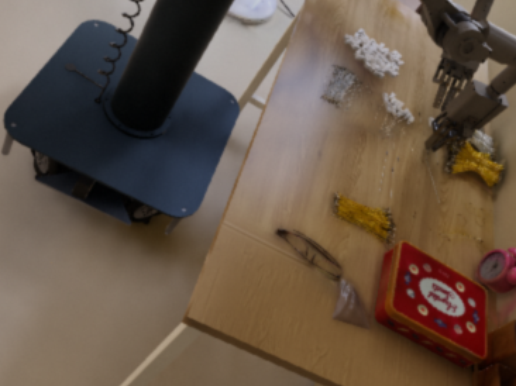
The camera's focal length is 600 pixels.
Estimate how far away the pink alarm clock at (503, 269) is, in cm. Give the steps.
Real size ≈ 8.9 cm
Edges: (503, 249), (503, 293)
Size in pixels = 293 − 249 = 44 px
Distance from the camera = focal length × real size / size in pixels = 600 × 8.9 / 44 = 121.4 cm
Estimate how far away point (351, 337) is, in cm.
101.4
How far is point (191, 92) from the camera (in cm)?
182.5
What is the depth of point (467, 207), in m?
1.39
